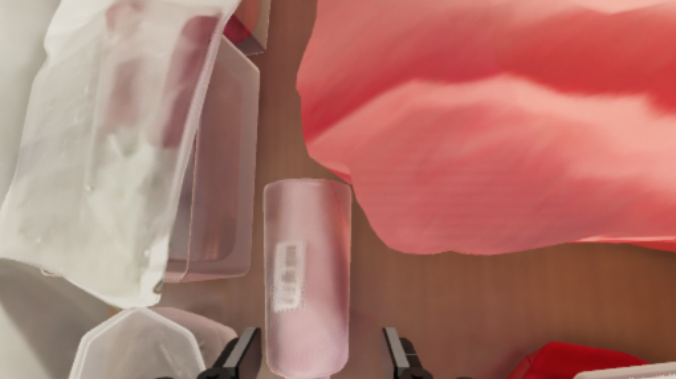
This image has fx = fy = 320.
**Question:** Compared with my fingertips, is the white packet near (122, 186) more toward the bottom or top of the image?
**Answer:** top

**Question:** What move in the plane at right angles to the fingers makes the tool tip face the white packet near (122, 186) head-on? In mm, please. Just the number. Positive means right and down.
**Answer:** [-102, -83]

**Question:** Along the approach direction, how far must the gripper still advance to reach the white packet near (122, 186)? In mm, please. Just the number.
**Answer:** 6

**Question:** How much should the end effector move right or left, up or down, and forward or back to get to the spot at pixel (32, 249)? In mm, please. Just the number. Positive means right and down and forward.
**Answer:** [-166, -46, 20]

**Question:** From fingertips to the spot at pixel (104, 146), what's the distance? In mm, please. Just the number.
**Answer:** 154

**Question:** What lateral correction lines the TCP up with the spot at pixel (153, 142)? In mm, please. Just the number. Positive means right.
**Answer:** -87

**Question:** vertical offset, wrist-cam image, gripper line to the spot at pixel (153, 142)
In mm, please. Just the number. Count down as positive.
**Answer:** -106

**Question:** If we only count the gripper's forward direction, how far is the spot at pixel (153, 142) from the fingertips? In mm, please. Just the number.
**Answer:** 10

